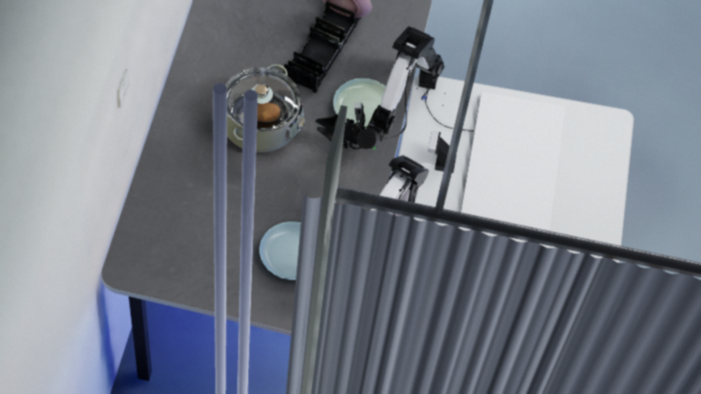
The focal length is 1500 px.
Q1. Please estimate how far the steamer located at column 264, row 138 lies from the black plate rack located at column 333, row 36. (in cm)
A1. 47 centimeters

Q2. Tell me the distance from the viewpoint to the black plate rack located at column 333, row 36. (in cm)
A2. 484 centimeters

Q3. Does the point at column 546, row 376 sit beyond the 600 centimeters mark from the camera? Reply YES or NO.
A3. NO

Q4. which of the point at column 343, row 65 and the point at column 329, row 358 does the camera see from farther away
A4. the point at column 343, row 65

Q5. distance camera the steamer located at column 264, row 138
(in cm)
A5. 459 centimeters

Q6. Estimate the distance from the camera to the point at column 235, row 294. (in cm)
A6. 441 centimeters

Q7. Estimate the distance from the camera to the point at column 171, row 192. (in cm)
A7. 458 centimeters

